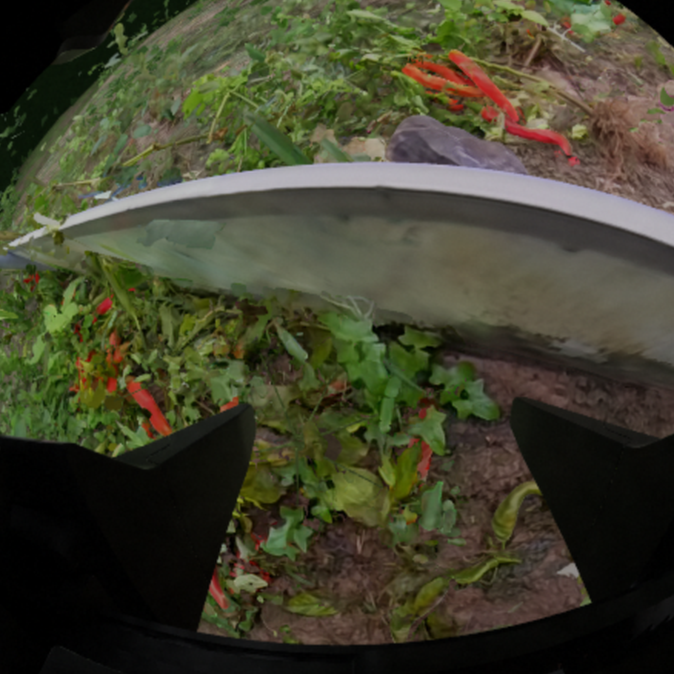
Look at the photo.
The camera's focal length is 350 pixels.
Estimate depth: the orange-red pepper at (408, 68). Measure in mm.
approximately 357 mm
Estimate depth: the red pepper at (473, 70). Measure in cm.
approximately 32.8 cm
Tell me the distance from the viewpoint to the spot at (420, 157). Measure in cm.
approximately 24.2 cm
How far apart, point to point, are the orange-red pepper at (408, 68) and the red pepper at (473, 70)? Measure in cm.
approximately 8.2 cm
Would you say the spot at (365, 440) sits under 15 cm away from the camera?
no
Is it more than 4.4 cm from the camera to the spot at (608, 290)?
yes
